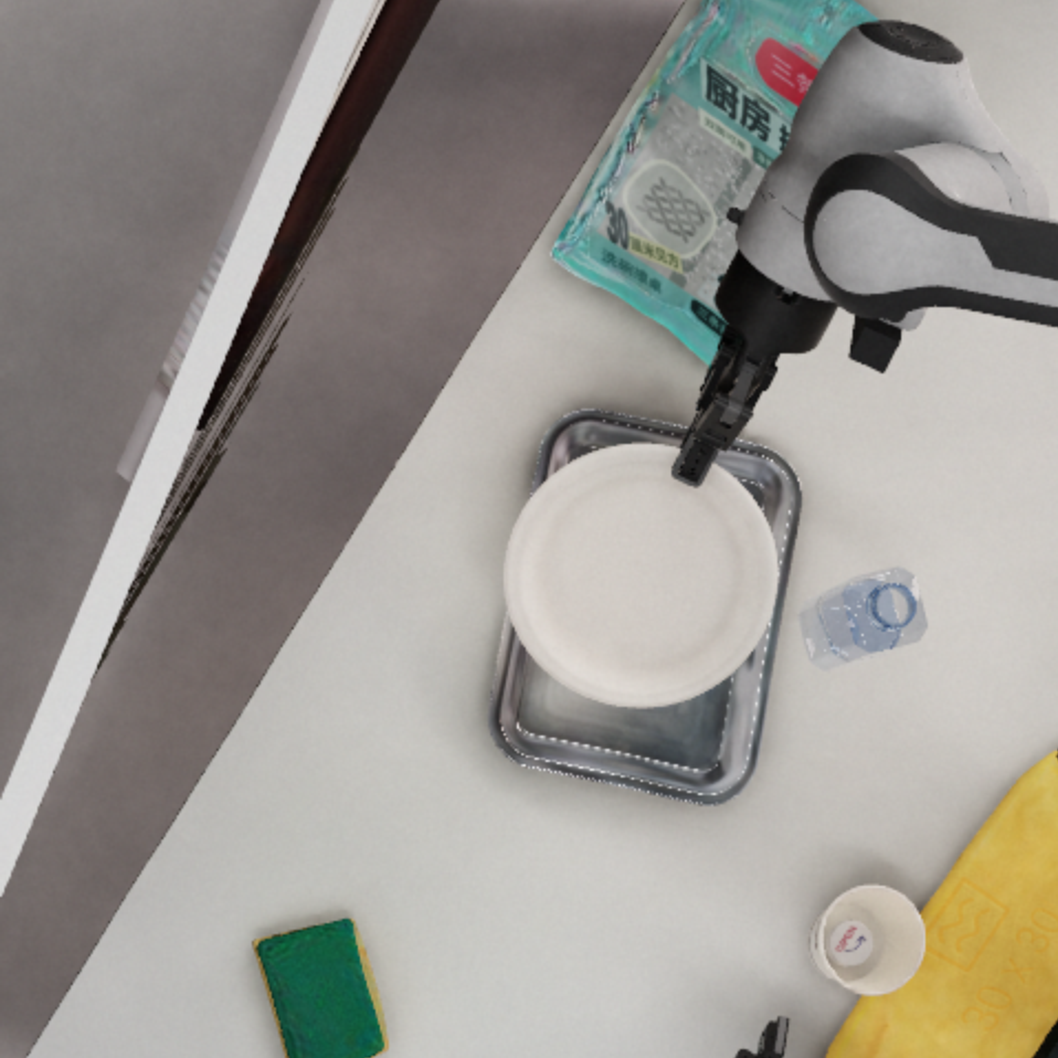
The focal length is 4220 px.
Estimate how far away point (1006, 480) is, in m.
3.015
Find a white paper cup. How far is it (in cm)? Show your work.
Location: (908, 937)
Edges: (841, 986), (896, 890)
Size in pixels = sqrt((896 - 841)^2 + (986 - 890)^2) = 111 px
Actual size ≈ 7.5 cm
Depth = focal length * actual size / size in pixels = 4220 * 7.5 / 111 = 285.1 cm
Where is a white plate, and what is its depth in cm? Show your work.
Location: (690, 579)
Edges: (503, 575), (776, 575)
Size in pixels = 776 - 503 = 273 px
Actual size ≈ 18.1 cm
Depth = focal length * actual size / size in pixels = 4220 * 18.1 / 273 = 279.8 cm
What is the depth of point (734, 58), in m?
2.991
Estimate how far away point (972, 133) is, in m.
2.618
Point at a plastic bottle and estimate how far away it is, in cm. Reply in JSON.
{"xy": [831, 619], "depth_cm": 286.3}
